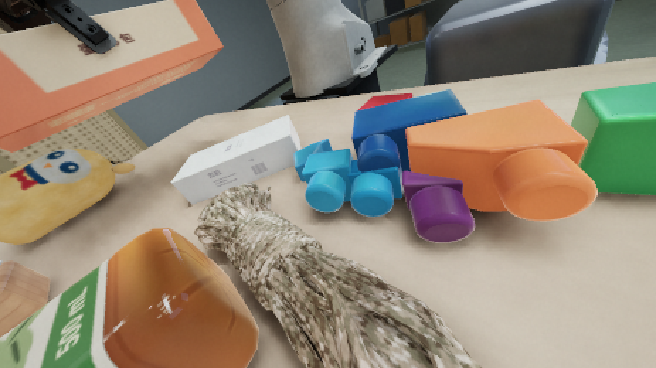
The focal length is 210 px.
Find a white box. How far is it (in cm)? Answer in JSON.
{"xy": [269, 157], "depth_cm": 21.2}
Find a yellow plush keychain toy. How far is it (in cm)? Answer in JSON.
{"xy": [51, 181], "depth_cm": 30.5}
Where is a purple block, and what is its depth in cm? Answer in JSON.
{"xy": [449, 211], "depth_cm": 9.4}
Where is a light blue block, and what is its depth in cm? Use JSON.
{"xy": [380, 191], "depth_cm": 12.0}
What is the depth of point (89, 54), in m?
0.19
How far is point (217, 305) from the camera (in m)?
0.08
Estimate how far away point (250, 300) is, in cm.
12.1
